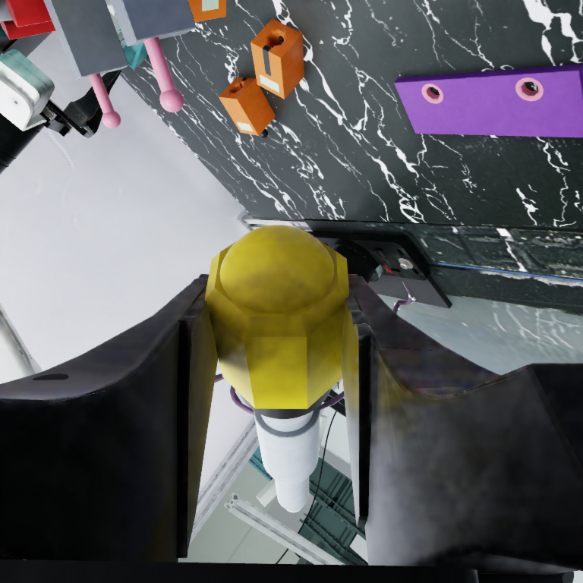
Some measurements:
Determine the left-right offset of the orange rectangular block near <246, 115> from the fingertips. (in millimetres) 47 left
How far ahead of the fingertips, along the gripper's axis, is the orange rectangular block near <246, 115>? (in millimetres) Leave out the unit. 328
